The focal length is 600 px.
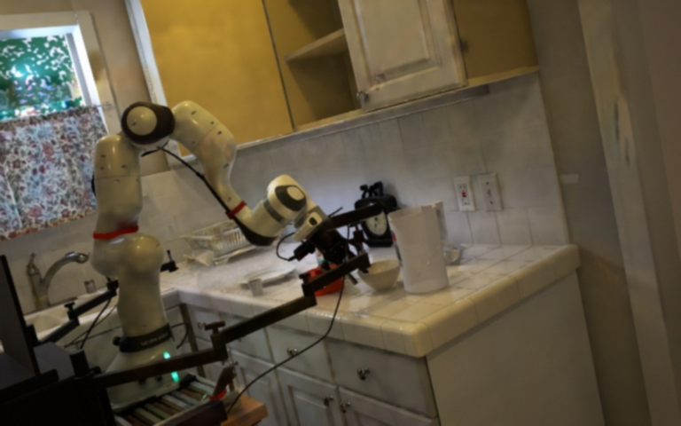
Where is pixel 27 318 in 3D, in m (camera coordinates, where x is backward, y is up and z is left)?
(-2.480, -0.436, 1.300)

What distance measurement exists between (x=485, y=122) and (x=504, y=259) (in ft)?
1.34

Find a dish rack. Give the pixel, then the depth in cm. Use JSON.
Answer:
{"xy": [229, 240], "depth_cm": 269.5}

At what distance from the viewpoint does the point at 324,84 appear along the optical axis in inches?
83.15

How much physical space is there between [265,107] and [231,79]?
14.2 centimetres

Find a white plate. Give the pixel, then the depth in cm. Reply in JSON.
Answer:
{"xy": [276, 273], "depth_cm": 213.8}

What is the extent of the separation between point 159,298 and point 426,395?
697 mm

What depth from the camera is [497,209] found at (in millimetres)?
1787

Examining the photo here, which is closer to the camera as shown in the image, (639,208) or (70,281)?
(639,208)

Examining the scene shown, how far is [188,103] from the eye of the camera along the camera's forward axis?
1.50m

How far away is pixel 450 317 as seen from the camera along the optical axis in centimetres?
131.9

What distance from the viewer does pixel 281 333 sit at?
176.3cm

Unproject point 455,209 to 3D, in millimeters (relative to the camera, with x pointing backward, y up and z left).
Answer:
(-1931, 10, -371)

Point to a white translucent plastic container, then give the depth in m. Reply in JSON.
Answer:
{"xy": [424, 277], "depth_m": 1.497}

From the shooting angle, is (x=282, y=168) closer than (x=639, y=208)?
No

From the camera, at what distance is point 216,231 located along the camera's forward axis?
10.321 ft

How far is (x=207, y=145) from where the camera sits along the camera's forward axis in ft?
4.90

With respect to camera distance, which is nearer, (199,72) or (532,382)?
(532,382)

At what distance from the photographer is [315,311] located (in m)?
1.57

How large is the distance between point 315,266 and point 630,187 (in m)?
1.08
